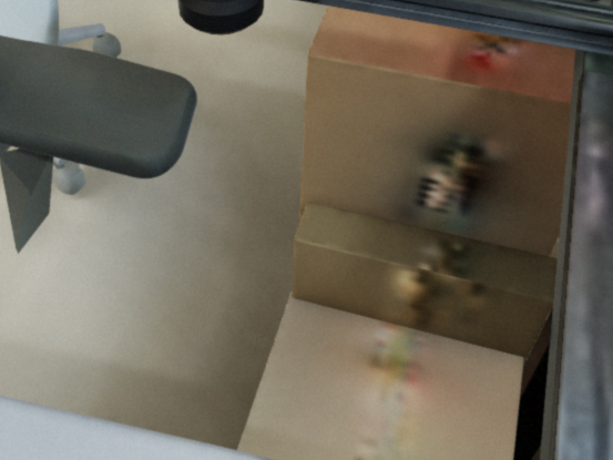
(1) Actual length of the cardboard box at <478, 273>, please. Report lengths in meters.
Solution: The physical length of the cardboard box at <478, 273> comes to roughly 0.239 meters.
